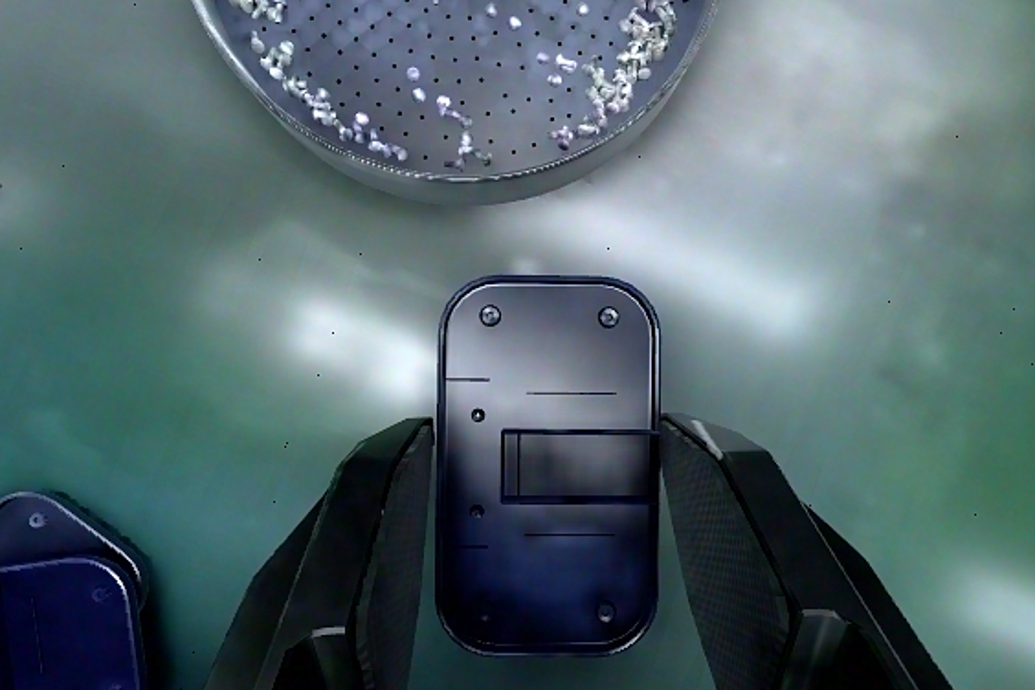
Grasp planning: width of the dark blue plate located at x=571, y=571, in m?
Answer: 0.041 m
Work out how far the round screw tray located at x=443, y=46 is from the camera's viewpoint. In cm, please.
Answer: 13.2 cm
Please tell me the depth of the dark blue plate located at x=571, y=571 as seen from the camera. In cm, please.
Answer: 10.8 cm
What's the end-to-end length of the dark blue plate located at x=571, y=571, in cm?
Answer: 7.1 cm
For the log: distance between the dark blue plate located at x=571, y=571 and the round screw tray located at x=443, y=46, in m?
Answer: 0.117 m
